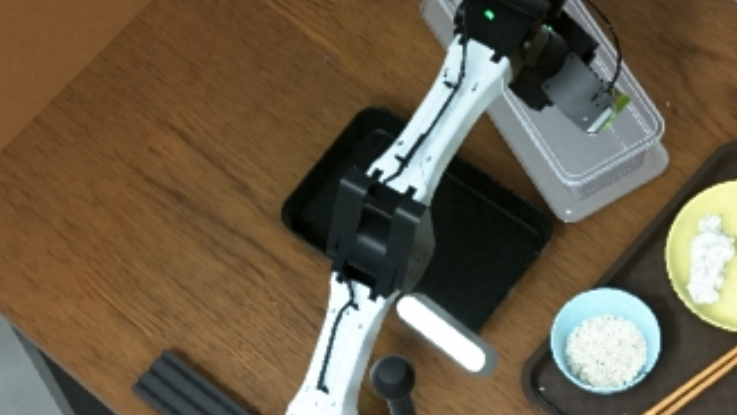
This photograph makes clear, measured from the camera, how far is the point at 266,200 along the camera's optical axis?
305.2cm

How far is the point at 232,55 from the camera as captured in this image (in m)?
3.132

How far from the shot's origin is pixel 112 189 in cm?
307.4

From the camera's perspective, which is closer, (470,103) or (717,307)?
(470,103)

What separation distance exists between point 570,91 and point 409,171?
0.281 m

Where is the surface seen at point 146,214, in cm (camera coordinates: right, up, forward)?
(-25.9, -0.8, 305.8)

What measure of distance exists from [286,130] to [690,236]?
0.492m

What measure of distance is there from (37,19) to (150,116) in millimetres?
205

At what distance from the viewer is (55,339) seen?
300.5 centimetres

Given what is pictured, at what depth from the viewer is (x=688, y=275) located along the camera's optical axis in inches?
116.49

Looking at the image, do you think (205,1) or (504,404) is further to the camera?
(205,1)

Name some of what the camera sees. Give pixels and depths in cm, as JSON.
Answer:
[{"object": "light blue bowl", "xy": [629, 309], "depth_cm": 292.5}, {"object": "rice leftovers", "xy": [602, 357], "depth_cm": 291.6}, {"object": "white crumpled paper waste", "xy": [717, 250], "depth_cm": 294.2}]

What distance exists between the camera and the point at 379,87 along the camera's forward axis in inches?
121.99

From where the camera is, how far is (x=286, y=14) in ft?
10.327

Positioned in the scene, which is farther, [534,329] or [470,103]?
[534,329]

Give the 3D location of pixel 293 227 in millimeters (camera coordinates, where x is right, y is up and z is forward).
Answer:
(-86, -24, 3029)

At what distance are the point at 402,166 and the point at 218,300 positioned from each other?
19.61 inches

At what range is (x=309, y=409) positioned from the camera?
8.950 feet
